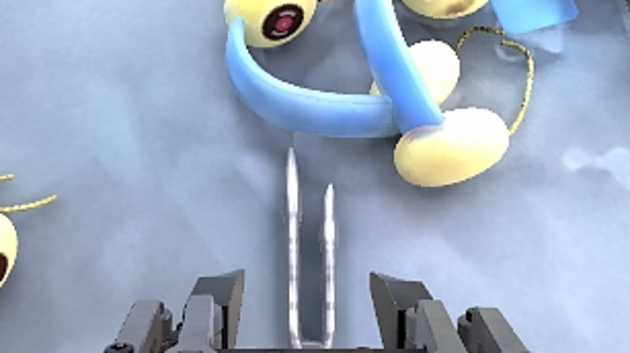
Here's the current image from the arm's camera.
> Estimate depth: the yellow blue accessory @ (286,1).
27.6 cm.
> the camera and the spot at (142,339) less than 20 cm apart?
Yes.
> Which is closer: the spot at (434,339), the spot at (42,202)?
The spot at (434,339).
> I'd like the distance from the camera to the spot at (278,13).
27.9 cm.
> What distance separates the spot at (331,113) from the camera?
25.3 cm.
> Looking at this photo, would you say the spot at (491,337) is nearer to the camera than the spot at (429,132)?
Yes.
> The yellow blue accessory @ (286,1) to the spot at (278,13), how far?
0.7 cm.
